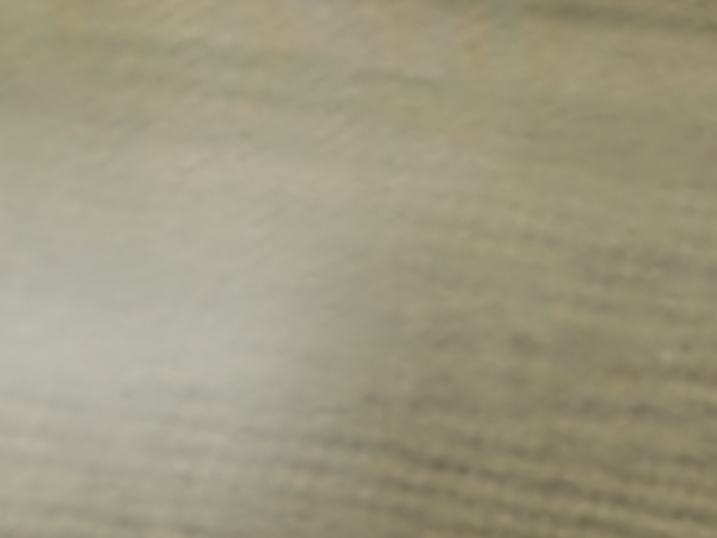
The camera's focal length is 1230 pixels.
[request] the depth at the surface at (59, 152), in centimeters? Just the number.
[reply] 20.9
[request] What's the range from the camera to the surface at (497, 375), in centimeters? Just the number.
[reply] 21.1
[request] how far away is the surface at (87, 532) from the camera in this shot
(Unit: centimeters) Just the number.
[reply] 20.4
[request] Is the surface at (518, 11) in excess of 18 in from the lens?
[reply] no
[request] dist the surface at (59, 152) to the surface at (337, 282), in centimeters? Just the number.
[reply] 5.3
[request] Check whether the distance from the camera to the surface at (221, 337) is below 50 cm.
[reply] yes
